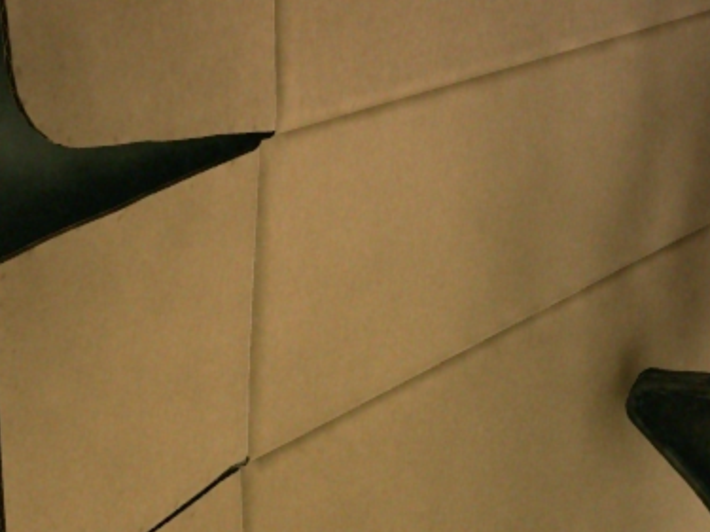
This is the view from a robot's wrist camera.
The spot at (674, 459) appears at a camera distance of 31.8 cm.
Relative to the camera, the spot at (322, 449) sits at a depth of 24.3 cm.
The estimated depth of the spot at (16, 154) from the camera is 17.4 cm.
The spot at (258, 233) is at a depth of 21.1 cm.
